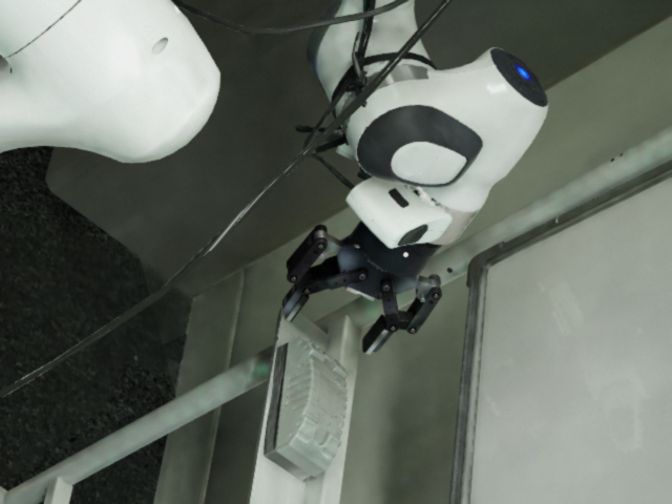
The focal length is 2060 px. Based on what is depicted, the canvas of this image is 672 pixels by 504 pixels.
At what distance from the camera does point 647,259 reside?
184.3 cm

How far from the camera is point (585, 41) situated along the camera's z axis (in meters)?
2.64

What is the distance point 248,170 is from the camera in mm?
2881

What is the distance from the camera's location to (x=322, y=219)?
9.646 ft

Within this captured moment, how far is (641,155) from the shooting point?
1944 mm

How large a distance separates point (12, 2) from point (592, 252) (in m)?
0.73

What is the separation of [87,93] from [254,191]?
1.54 meters

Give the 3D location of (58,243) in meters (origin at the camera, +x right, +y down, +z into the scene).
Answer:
(-0.394, -0.013, 2.921)

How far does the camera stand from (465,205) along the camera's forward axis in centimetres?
183.6

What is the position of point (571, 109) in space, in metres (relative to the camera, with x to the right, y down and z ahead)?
(0.303, -0.183, 2.649)

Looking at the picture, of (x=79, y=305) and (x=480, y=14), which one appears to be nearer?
(x=480, y=14)

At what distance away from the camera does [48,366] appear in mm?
1371

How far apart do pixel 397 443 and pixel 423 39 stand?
1.754 feet

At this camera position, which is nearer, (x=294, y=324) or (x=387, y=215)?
(x=387, y=215)

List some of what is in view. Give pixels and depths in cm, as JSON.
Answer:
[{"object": "grey whiteboard eraser", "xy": [308, 376], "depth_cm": 202.7}]

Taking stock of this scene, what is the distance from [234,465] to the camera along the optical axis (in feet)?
9.03

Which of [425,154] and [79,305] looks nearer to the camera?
[425,154]

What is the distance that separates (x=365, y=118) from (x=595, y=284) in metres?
0.28
